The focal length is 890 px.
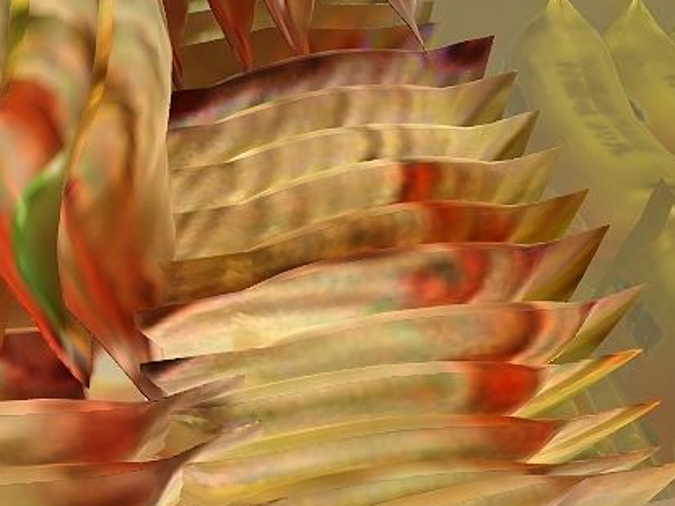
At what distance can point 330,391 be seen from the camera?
20.3 centimetres

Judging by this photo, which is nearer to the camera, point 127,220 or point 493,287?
point 127,220

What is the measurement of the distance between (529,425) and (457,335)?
25 millimetres

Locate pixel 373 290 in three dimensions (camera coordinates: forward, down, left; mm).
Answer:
(222, 9, -9)

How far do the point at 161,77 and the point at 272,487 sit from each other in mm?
90

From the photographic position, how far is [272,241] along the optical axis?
0.231 m

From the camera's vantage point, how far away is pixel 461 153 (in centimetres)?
25.6

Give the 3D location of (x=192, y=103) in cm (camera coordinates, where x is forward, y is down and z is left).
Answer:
(26.6, -4.5, 4.4)

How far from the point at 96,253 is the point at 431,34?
0.171m

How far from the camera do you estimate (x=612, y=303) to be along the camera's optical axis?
0.729 ft

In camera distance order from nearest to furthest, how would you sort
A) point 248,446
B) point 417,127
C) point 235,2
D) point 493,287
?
point 248,446 < point 493,287 < point 417,127 < point 235,2

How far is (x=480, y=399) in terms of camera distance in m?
0.203

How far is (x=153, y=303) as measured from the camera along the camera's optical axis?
225mm

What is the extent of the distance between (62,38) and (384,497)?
0.369 feet

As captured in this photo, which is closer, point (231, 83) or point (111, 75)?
point (111, 75)

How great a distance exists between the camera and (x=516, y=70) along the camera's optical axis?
0.910 feet

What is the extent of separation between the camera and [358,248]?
0.757 ft
